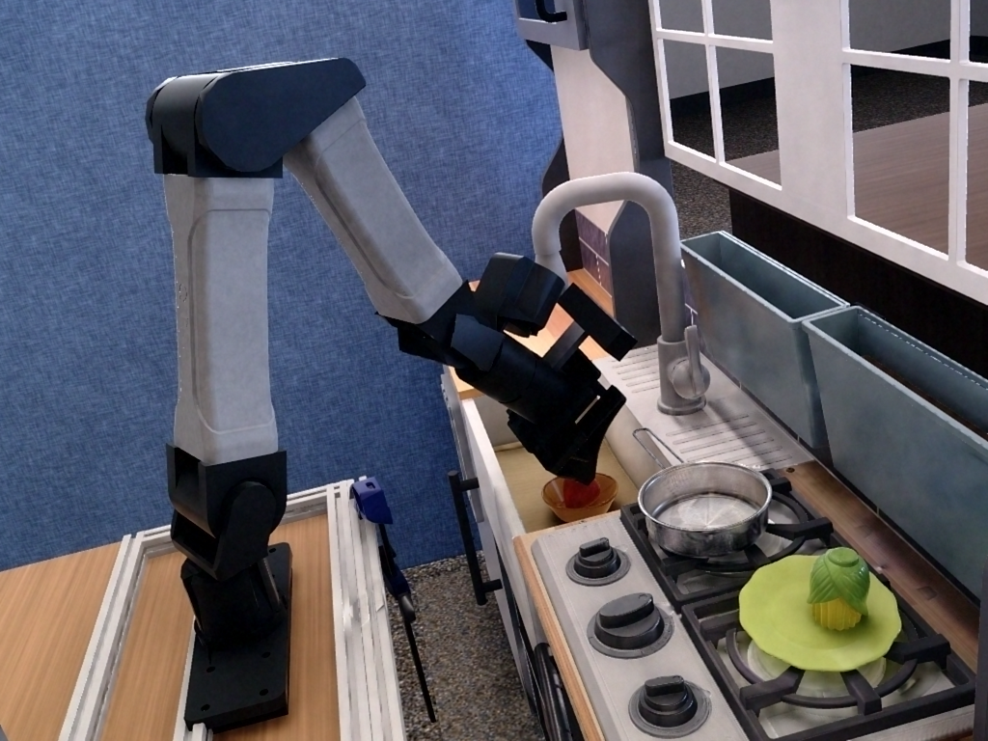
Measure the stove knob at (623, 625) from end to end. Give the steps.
Actual size ≈ 4.6 cm
Endpoints: (596, 636), (659, 611)
Size in pixels = √((659 − 596)² + (636 − 611)²) = 68 px
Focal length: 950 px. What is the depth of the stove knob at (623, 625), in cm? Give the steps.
Distance = focal length × actual size / size in pixels = 950 × 4.6 / 68 = 64.3 cm
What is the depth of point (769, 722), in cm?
56.2
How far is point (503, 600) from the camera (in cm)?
133.2
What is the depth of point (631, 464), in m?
1.042
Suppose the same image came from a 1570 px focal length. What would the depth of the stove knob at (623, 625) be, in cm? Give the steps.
Distance = focal length × actual size / size in pixels = 1570 × 4.6 / 68 = 106.2 cm
